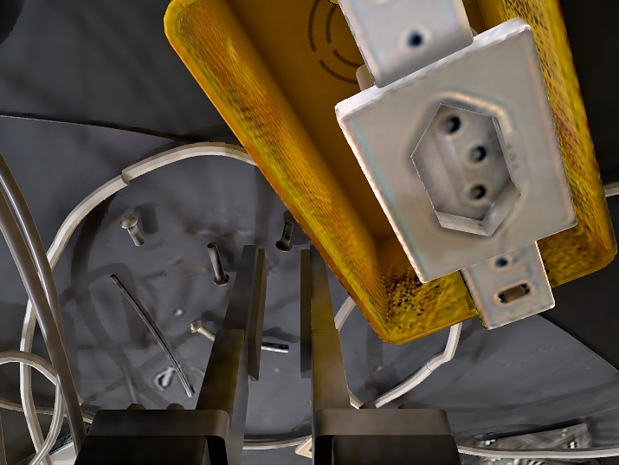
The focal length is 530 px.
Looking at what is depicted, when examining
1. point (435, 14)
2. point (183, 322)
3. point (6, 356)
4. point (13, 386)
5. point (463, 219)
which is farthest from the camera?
point (13, 386)

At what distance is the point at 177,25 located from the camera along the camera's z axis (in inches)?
3.75

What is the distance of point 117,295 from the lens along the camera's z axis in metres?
0.202

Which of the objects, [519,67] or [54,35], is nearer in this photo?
[519,67]

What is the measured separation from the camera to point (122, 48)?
0.144 m

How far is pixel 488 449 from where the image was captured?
0.241 metres

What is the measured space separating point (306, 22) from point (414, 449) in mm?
102

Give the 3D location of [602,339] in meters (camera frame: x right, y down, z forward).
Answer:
(0.122, 0.045, 0.224)

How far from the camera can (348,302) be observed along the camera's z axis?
18.8 cm

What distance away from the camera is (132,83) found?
150 millimetres

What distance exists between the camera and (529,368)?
0.233m

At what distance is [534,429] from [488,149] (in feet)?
0.666

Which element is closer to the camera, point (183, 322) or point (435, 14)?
point (435, 14)

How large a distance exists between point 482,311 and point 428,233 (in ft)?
0.113

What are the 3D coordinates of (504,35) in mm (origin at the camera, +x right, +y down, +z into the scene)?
(34, -34, 94)

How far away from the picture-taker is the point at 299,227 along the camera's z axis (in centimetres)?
18.2

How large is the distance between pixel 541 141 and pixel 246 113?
60mm
